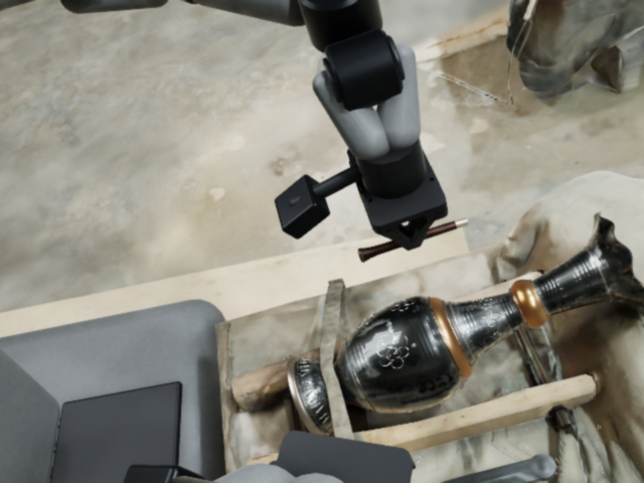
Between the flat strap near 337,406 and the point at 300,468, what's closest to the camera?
point at 300,468

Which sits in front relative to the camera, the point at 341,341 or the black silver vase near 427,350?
black silver vase near 427,350

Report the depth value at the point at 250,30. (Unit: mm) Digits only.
1655

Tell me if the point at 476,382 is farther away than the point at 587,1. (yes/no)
No.

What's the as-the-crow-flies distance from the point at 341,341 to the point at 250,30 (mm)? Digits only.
1055

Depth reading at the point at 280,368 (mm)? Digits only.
765

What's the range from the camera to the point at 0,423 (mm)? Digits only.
764

